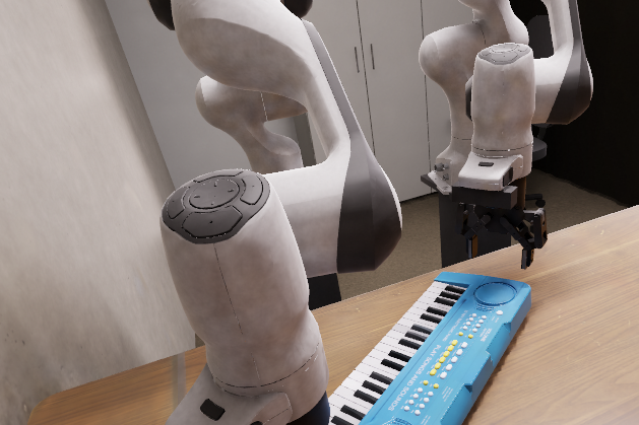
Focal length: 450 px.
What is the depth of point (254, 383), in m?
0.314
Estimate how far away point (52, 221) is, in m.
0.991
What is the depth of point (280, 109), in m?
0.889
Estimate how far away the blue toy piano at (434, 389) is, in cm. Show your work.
Real span ≈ 16.4 cm
Endpoints: (370, 352), (470, 410)
Span in the image = √((470 - 370)² + (410 - 352)²) = 116 px
Depth = focal length · real span / span in the image = 450 · 16.4 / 116 = 63.6 cm
